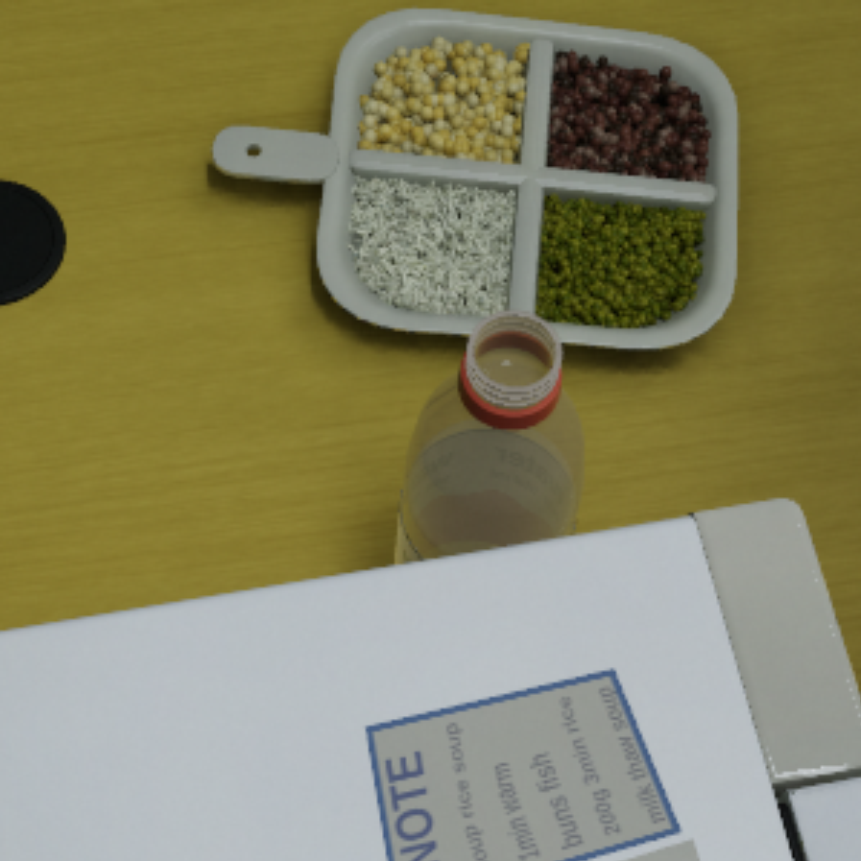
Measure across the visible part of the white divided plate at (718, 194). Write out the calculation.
Real size ≈ 21.5 cm
Opposite edges: (213, 153), (736, 195)
Size in pixels = √((736 - 213)² + (195 - 153)²) = 525 px
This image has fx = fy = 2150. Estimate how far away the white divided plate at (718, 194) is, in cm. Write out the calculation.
Depth = focal length × real size / size in pixels = 2150 × 21.5 / 525 = 88.0 cm
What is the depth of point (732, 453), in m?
0.85
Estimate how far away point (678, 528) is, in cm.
56.1
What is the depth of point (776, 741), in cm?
53.6
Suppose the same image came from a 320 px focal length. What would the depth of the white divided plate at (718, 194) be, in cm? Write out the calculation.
Depth = focal length × real size / size in pixels = 320 × 21.5 / 525 = 13.1 cm
